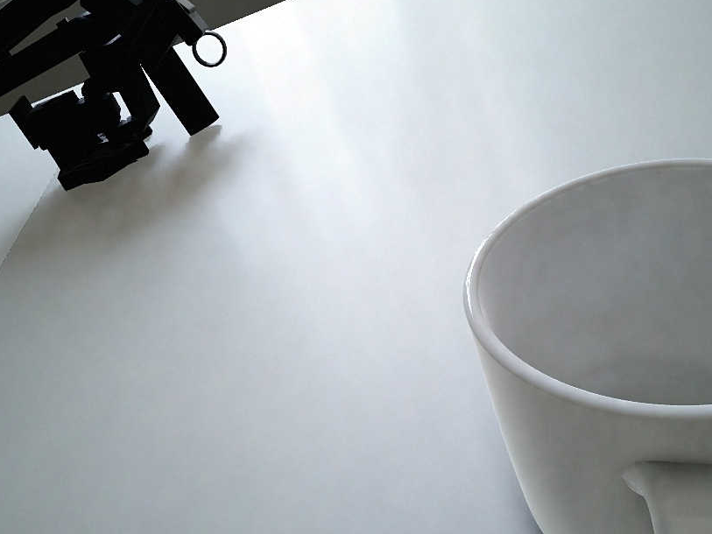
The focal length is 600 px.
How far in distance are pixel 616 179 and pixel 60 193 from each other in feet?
1.785

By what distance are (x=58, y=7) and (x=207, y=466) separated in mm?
446

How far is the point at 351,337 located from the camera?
28.0 cm

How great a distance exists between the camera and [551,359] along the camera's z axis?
0.636 ft

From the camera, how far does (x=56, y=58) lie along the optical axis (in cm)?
52.1

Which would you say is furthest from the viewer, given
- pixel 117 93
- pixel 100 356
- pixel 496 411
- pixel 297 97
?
pixel 117 93

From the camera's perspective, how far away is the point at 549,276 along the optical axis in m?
0.178

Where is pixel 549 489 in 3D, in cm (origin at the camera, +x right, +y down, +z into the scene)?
(4.6, 5.4, 14.3)

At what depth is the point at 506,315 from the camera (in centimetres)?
16.8

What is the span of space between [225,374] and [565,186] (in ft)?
0.613

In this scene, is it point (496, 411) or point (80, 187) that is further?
point (80, 187)

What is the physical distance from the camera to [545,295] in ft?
0.591

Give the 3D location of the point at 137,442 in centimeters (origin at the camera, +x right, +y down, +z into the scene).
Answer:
(-10.1, 8.1, 26.9)

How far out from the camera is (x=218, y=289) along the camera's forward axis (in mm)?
349

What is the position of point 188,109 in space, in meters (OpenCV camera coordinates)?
(-0.157, -0.147, 0.560)

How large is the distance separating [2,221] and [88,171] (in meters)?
0.100

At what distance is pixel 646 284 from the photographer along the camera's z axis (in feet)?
0.603

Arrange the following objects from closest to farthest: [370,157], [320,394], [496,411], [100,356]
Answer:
[496,411]
[320,394]
[100,356]
[370,157]

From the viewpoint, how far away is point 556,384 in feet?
0.379

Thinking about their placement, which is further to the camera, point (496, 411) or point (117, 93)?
point (117, 93)

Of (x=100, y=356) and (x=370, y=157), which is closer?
(x=100, y=356)

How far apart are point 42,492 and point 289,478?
122 mm

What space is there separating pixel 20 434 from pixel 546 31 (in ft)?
1.568
